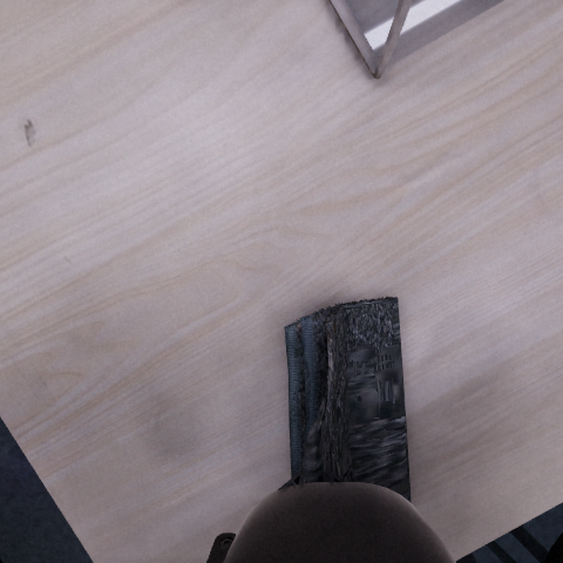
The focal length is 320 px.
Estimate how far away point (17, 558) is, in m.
0.84
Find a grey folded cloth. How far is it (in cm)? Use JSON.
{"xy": [364, 379], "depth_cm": 19.4}
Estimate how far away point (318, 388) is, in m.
0.20
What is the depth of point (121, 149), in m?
0.20
